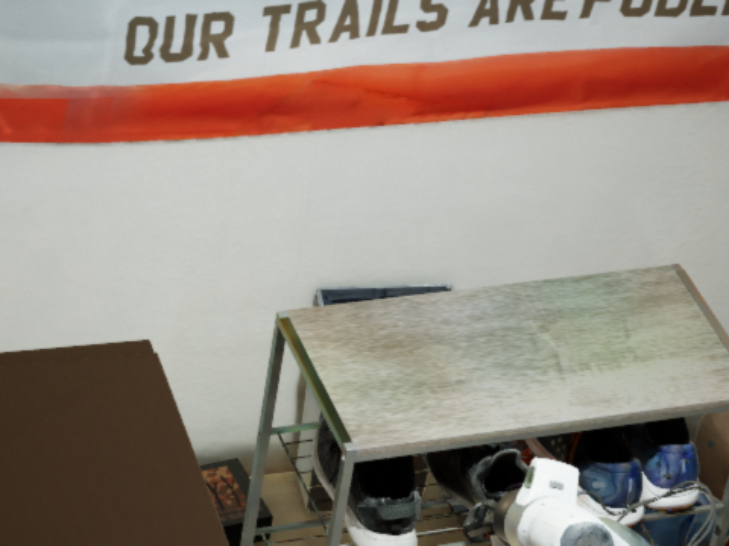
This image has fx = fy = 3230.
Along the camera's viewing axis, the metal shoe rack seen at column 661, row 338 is 457 cm out.
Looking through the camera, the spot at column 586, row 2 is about 478 cm away.
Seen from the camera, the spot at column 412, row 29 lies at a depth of 470 cm.
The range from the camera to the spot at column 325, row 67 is 470 cm.
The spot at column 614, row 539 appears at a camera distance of 408 cm.
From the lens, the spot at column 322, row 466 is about 453 cm away.
